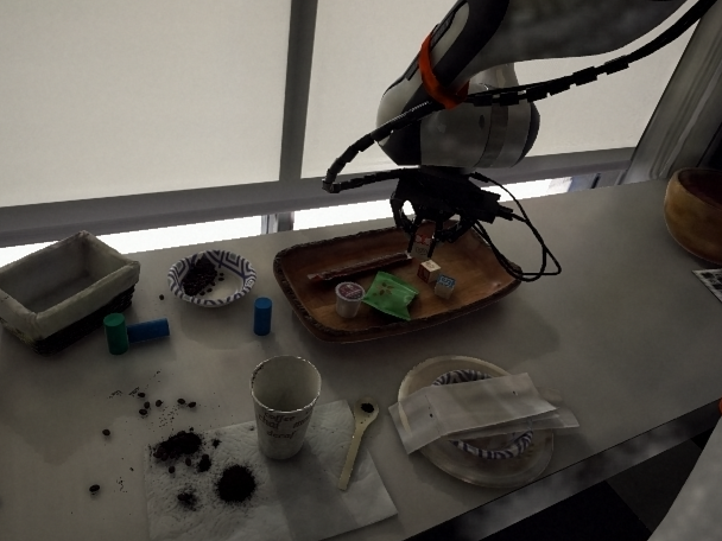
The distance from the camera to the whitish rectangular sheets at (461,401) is 29.1 in.
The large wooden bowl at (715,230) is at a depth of 45.7 in.
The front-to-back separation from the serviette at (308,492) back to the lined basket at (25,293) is 5.7 in.
